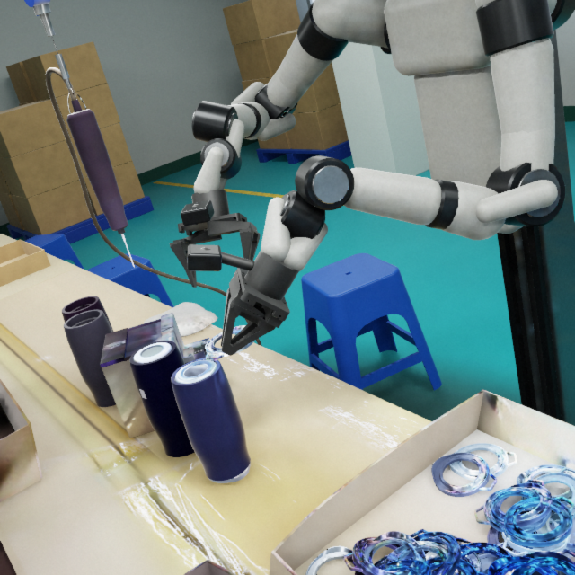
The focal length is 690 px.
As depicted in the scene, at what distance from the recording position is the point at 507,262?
132.5 cm

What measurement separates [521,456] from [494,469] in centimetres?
4.4

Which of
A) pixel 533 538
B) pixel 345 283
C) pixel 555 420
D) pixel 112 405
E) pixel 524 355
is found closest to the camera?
pixel 533 538

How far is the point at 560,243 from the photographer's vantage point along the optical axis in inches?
50.44

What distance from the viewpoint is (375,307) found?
227.5 cm

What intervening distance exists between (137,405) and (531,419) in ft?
2.046

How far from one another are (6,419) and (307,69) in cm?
88.1

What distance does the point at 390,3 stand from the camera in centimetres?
110.1

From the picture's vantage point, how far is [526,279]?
1314 millimetres

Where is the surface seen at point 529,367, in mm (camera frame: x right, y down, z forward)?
(498, 166, 1416)

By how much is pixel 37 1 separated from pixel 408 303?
1623 millimetres

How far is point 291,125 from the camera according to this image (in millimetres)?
1365

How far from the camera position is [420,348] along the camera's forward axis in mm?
2362

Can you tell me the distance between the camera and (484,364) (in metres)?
2.485

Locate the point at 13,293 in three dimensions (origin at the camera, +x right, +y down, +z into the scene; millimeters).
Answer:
(-853, 18, 2139)

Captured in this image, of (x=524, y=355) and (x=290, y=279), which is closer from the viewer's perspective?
(x=290, y=279)

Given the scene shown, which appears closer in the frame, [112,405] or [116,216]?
[116,216]
